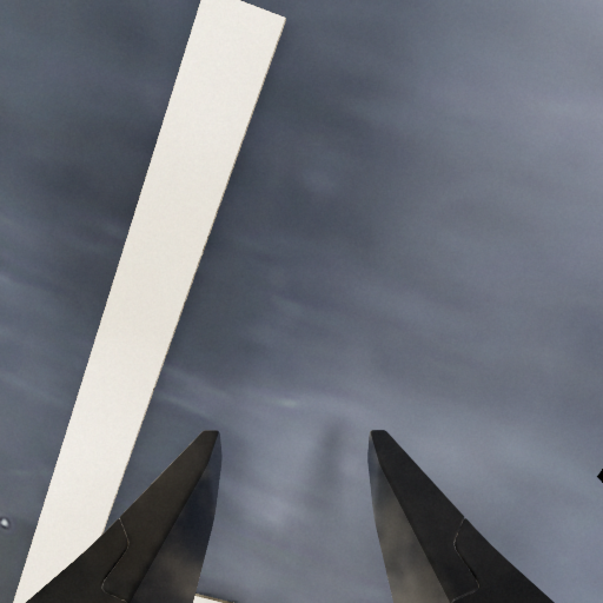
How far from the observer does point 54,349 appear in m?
0.171

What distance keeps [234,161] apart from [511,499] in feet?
0.449

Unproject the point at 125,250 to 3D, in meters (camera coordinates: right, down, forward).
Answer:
(-0.059, -0.017, 0.156)

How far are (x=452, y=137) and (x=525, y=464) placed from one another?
0.101 metres

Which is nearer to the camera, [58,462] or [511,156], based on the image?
[511,156]

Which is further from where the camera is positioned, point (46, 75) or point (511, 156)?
point (46, 75)

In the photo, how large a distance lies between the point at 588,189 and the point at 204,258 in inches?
4.51

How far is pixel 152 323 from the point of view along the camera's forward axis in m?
0.159

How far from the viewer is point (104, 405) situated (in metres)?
0.168

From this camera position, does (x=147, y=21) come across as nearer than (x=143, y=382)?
Yes

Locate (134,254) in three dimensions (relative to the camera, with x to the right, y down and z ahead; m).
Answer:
(-0.056, -0.016, 0.156)

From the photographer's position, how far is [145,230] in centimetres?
15.3

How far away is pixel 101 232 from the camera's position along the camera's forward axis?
0.520ft

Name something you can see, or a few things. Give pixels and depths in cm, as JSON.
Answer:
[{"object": "beige cardboard strip", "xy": [230, 92], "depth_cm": 14.0}]

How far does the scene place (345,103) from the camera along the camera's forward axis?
13.5cm

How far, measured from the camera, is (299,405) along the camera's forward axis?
0.154 m

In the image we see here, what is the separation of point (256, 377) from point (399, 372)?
1.87 inches

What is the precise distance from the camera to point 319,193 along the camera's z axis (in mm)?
141
